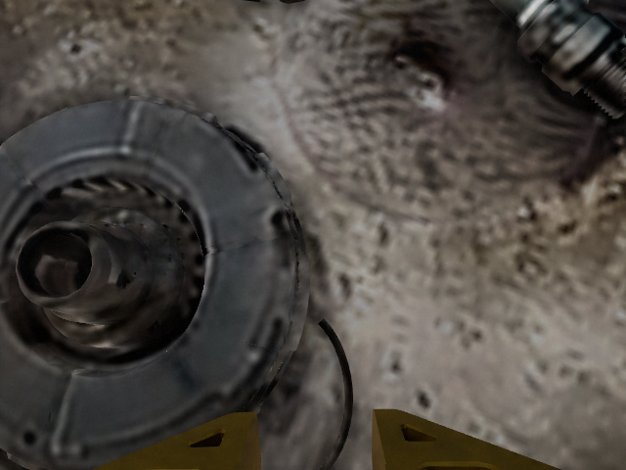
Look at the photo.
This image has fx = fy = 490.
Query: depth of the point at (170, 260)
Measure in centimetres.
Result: It's 12.9 cm away.
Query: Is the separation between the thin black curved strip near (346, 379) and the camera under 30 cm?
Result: Yes.
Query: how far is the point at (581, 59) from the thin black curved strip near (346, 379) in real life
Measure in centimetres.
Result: ~10.5 cm
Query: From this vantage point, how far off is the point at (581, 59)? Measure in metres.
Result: Close to 0.131 m.
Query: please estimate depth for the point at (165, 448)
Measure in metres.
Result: Roughly 0.073 m.
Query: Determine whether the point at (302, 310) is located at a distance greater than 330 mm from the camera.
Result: No.
